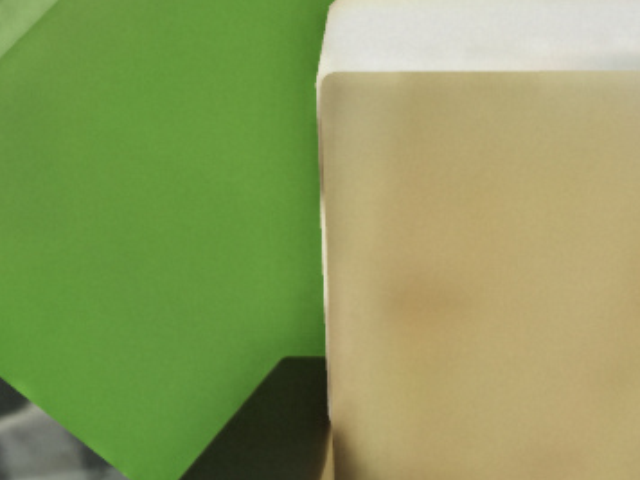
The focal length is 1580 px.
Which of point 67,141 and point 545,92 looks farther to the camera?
point 67,141

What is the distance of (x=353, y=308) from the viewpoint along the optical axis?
9.7cm

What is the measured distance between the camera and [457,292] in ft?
0.314

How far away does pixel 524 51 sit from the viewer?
9.1 centimetres

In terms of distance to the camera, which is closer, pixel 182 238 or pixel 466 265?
pixel 466 265

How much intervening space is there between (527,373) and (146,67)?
0.047 meters

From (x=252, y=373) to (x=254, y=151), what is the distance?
0.071 ft

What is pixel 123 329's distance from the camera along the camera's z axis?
140 mm

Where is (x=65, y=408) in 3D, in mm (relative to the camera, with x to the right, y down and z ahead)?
(-23, 15, 145)

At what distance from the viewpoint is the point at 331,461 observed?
101 millimetres

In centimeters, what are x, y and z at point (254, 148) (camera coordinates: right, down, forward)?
(-0.5, -0.8, 13.2)

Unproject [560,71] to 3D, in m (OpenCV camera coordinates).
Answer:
(0.014, -0.010, 0.089)

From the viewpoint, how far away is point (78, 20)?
0.418 ft

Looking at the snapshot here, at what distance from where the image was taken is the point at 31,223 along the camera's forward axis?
5.36 inches

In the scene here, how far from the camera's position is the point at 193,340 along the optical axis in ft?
0.461

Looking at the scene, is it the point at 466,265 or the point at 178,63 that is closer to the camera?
the point at 466,265

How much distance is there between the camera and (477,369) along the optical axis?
0.322 feet

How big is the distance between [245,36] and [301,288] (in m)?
0.023
